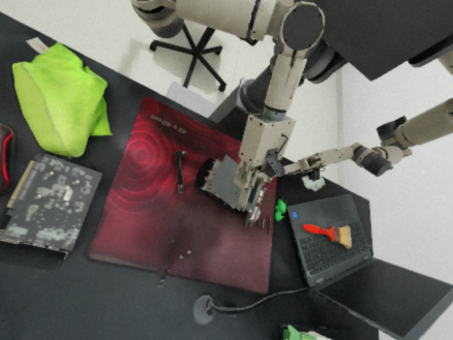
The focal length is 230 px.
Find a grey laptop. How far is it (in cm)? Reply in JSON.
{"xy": [413, 292], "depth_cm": 63.5}
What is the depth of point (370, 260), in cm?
81.7
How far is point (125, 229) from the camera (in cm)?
47.9
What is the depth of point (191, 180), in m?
0.583
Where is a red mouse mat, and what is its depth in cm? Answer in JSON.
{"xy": [221, 252], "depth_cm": 57.3}
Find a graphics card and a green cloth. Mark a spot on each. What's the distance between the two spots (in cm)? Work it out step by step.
Graphics card: pixel (49, 201), depth ≈ 40.1 cm
Green cloth: pixel (71, 92), depth ≈ 45.4 cm
Offset in the image plane ≈ 20.7 cm
Depth offset = 45.4 - 40.1 = 5.3 cm
Distance = √(offset in the image plane² + depth offset²) = √(20.7² + 5.3²) = 21.4 cm
